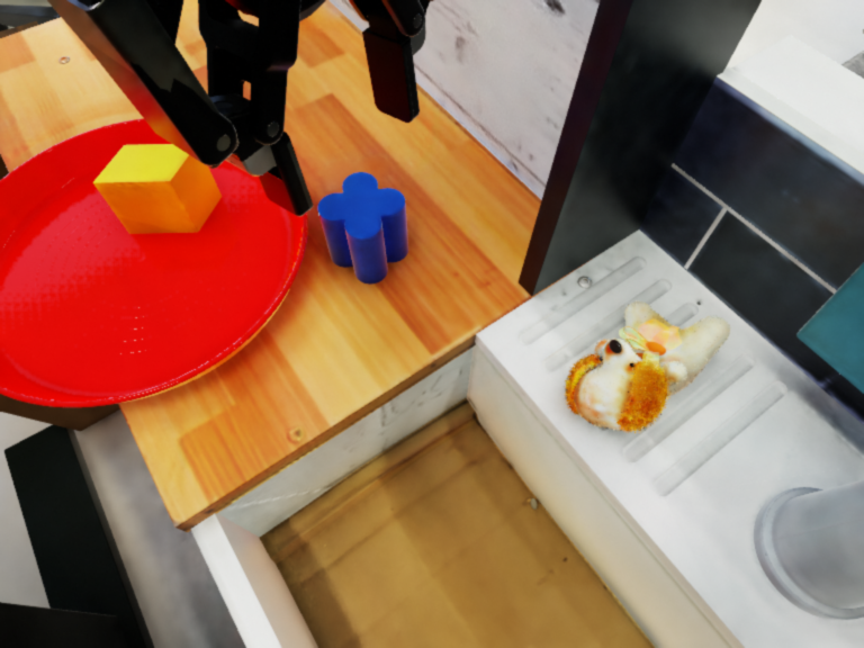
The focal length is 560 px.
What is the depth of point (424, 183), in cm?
33.3
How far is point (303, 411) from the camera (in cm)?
26.3
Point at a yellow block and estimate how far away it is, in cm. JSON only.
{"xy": [126, 185], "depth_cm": 27.9}
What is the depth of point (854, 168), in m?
0.20
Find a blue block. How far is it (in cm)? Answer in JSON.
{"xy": [351, 241], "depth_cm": 26.8}
